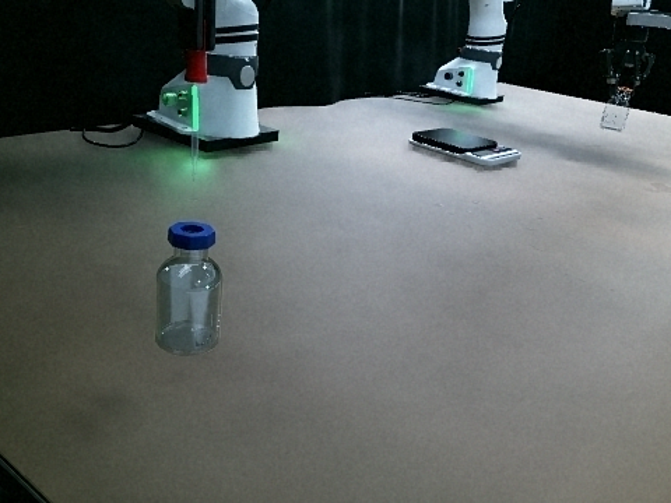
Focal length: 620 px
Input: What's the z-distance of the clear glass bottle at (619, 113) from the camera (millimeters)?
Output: ~1460 mm
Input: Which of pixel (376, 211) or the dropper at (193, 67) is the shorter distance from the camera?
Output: the dropper at (193, 67)
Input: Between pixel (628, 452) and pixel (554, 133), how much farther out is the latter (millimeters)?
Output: ~1170 mm
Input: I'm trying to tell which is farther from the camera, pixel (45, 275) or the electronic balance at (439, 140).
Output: the electronic balance at (439, 140)
